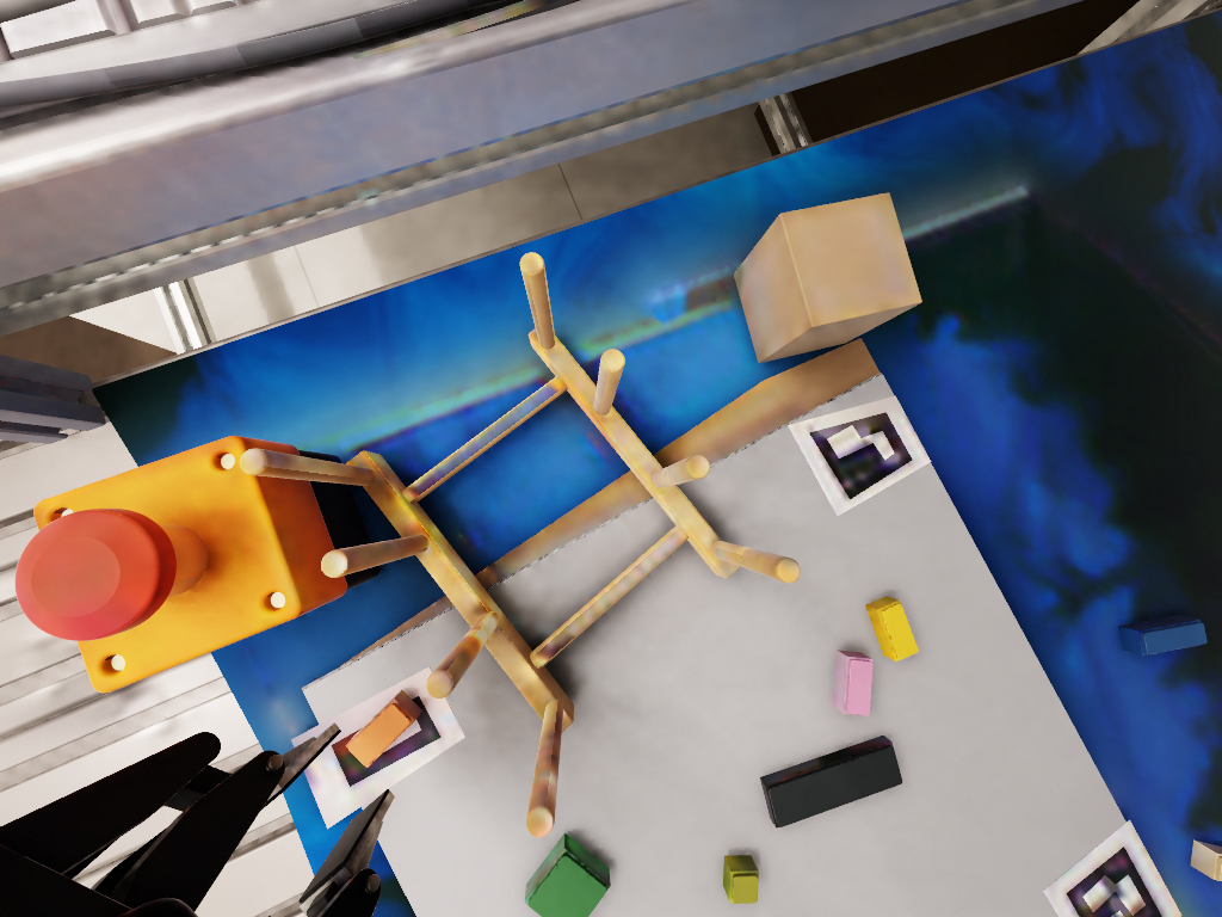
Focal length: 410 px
the black block @ column 863, row 773 distance to camera:
23.2 cm
physical length of the black block @ column 863, row 773:
8.0 cm
